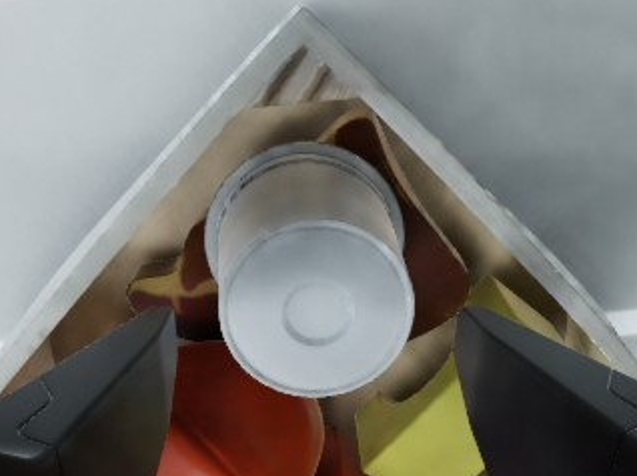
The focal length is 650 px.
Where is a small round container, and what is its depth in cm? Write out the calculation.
Position in the image: (323, 259)
Opposite edges: (218, 287), (402, 250)
Size in pixels = sqrt((402 - 218)^2 + (287 - 250)^2) = 188 px
Actual size: about 3.5 cm
Distance from the camera = focal length * actual size / size in pixels = 650 * 3.5 / 188 = 12.1 cm
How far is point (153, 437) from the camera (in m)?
0.09
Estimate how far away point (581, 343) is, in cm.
16.5
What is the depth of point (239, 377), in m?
0.16
